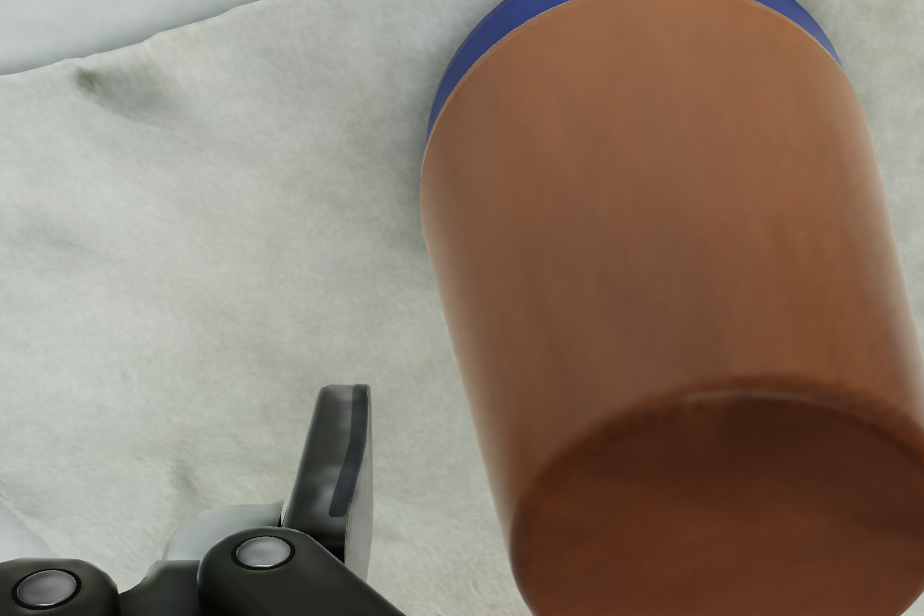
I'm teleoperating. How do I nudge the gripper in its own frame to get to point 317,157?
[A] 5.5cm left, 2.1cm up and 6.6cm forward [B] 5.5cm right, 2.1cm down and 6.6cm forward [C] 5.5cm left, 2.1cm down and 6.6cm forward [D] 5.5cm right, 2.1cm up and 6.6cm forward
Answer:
[A]
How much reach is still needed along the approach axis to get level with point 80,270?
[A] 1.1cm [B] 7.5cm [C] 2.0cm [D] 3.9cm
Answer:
[B]
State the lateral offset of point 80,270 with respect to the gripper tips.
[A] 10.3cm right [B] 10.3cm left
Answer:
[B]
